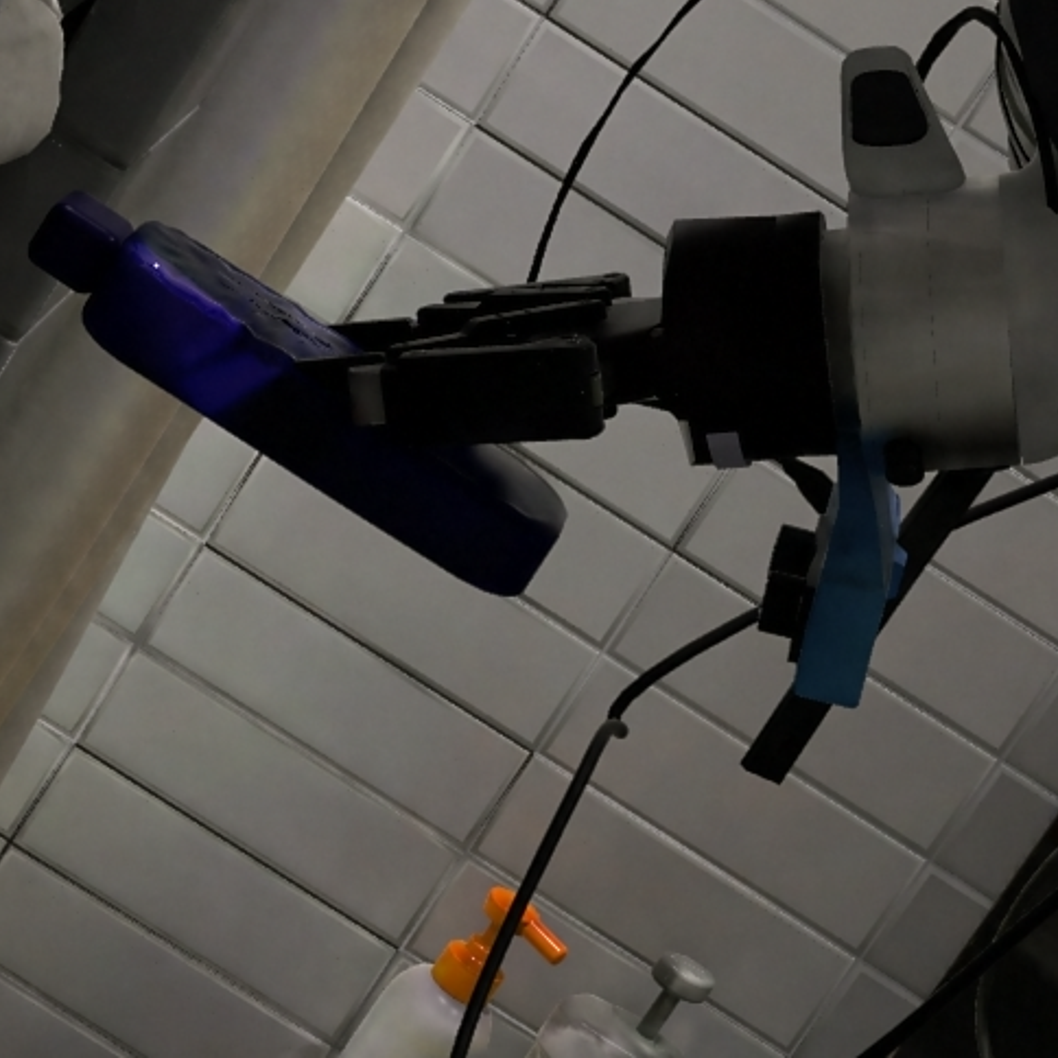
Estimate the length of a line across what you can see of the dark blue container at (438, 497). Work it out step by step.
Real size ≈ 15.8 cm
Opposite edges: (107, 267), (548, 553)
Apparent size = √((548 − 107)² + (553 − 267)²) = 526 px
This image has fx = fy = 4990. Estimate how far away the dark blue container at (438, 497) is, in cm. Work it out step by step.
Depth = focal length × real size ÷ apparent size = 4990 × 15.8 ÷ 526 = 149.9 cm
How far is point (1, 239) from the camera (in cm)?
176.6
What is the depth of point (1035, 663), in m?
2.894
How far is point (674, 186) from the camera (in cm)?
284.7
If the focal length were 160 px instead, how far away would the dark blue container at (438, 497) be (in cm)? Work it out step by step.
Depth = focal length × real size ÷ apparent size = 160 × 15.8 ÷ 526 = 4.8 cm
